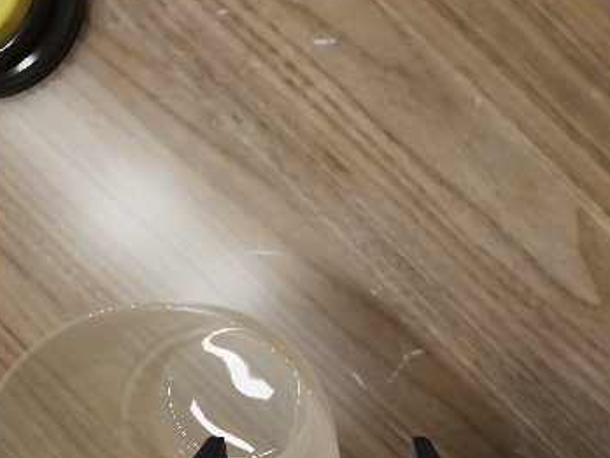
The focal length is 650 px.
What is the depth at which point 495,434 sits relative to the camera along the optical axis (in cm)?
25.7

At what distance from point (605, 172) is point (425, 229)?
0.075 meters

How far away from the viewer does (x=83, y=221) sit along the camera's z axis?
0.273 meters

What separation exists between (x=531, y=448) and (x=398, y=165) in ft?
0.414

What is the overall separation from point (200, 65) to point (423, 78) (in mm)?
90

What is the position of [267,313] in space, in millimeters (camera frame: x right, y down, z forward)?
(-15, 34, 266)

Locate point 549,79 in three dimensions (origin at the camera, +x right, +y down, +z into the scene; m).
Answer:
(0.098, -0.059, 0.259)

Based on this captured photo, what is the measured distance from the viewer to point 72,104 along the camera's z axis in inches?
10.82

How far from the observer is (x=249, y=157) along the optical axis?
26.8 centimetres

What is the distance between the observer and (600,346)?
0.254m

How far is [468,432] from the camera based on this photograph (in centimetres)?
25.8

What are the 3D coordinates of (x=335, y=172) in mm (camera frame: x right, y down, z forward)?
(13, -23, 265)

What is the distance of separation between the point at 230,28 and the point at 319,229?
0.290ft

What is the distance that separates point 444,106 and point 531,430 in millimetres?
135

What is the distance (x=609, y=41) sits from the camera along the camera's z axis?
25.7cm

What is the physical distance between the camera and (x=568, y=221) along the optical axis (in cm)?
25.7

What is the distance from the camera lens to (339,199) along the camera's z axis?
26.5 centimetres

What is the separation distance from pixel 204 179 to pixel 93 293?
0.065 meters
